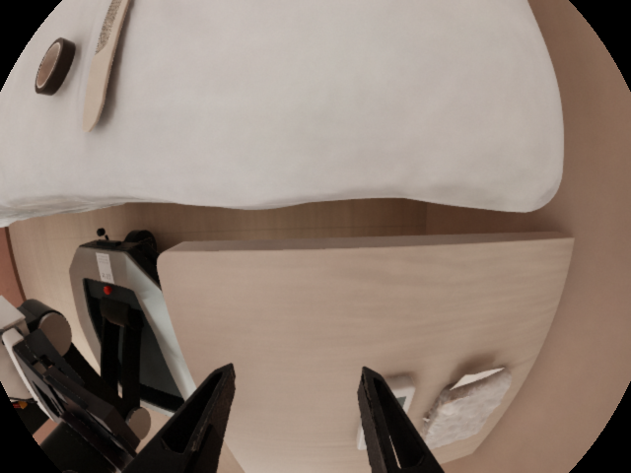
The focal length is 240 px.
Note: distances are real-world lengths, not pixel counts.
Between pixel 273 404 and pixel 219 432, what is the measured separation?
0.201 meters

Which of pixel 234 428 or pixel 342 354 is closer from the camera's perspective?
pixel 342 354

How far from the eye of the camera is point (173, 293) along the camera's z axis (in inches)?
7.51

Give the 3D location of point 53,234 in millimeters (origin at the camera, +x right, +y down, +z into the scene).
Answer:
(-1379, -13, 711)

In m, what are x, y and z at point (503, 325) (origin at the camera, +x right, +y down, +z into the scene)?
(0.207, 0.098, 0.194)

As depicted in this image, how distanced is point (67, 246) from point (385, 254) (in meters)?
1.389

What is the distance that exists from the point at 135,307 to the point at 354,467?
2.049ft

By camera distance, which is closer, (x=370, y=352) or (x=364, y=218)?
(x=370, y=352)

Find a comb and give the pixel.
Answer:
[98, 101]

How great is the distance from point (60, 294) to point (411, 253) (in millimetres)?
1724

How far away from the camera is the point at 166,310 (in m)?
0.461

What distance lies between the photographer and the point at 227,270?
0.183 m

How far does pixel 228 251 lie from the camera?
18.0 cm

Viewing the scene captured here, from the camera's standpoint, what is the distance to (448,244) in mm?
175

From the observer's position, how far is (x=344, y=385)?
21.0 centimetres

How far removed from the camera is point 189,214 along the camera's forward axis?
67.5cm

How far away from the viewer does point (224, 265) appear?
0.599 feet

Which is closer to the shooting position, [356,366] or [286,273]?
[286,273]
